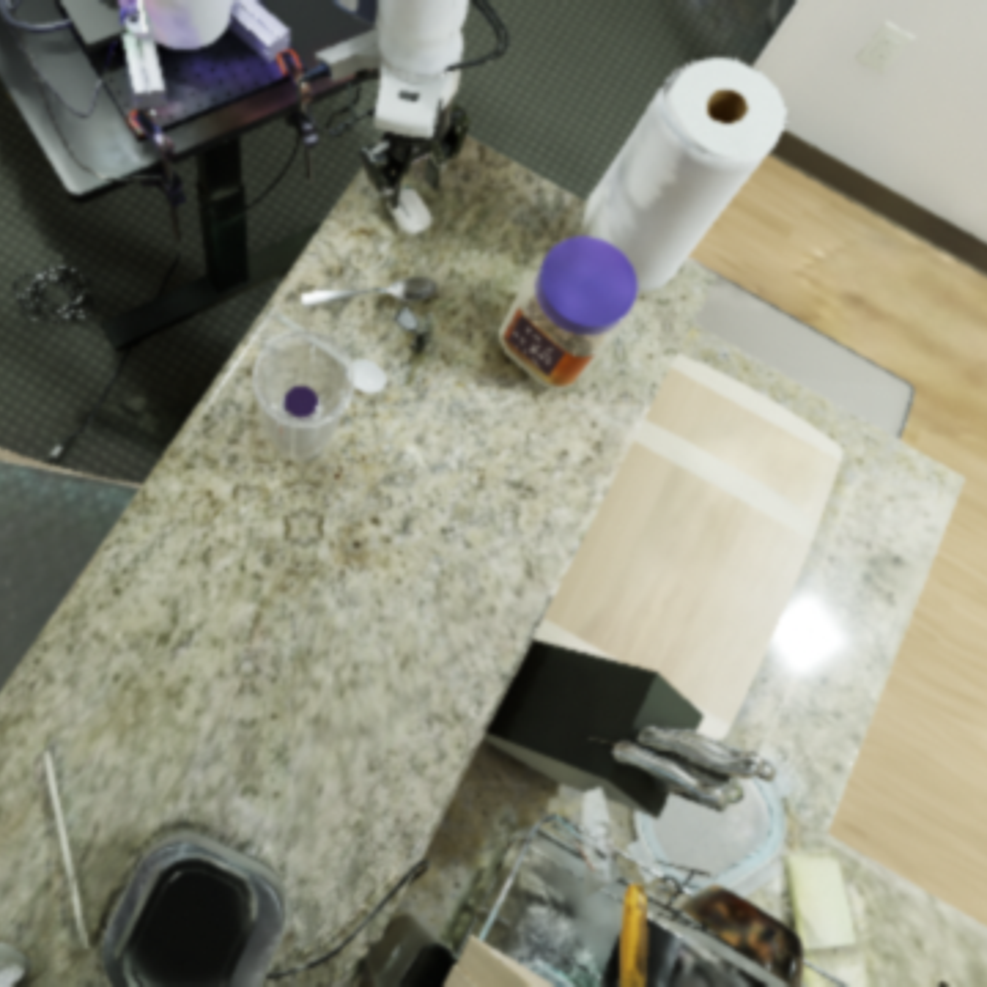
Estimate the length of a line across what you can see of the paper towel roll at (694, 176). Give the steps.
Physical size ≈ 13.7 cm
Endpoints: (633, 129), (728, 202)
Apparent size = √((728 - 633)² + (202 - 129)²) = 120 px
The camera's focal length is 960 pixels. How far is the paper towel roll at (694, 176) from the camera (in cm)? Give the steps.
Distance = focal length × physical size / apparent size = 960 × 13.7 / 120 = 109.6 cm
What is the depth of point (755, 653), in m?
1.258
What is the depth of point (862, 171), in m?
2.467
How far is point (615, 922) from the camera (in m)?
1.171
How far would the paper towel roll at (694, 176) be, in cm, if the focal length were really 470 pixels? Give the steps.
Distance = focal length × physical size / apparent size = 470 × 13.7 / 120 = 53.7 cm
